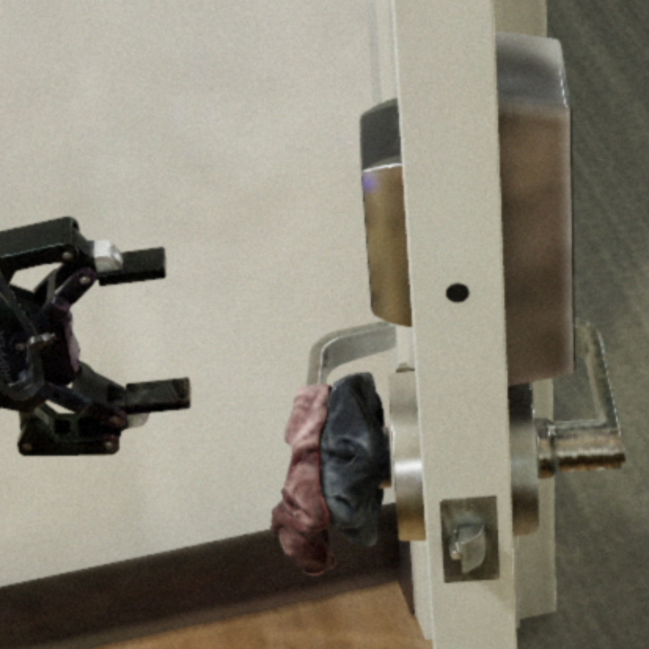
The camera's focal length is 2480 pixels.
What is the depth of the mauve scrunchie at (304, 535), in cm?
135.4
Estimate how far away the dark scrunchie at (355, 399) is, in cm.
135.7
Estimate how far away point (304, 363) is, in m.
2.476
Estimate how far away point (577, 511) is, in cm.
273.4
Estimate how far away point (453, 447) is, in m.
1.241
